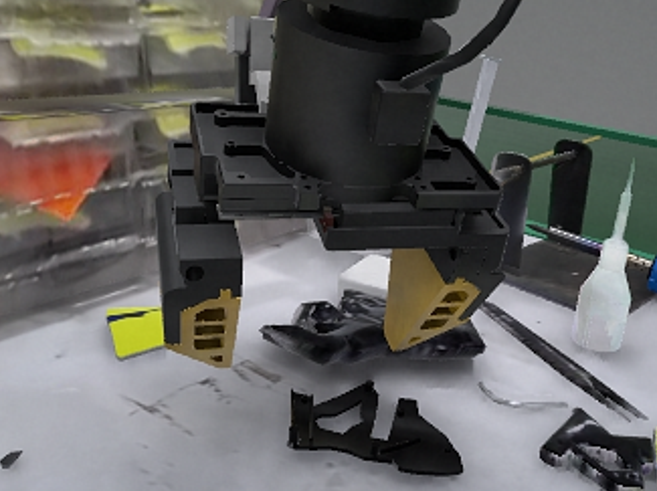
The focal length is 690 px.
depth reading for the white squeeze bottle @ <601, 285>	0.366 metres.
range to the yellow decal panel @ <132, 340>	0.350 metres.
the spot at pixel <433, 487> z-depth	0.265 metres.
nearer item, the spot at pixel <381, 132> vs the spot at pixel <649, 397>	The spot at pixel <381, 132>.
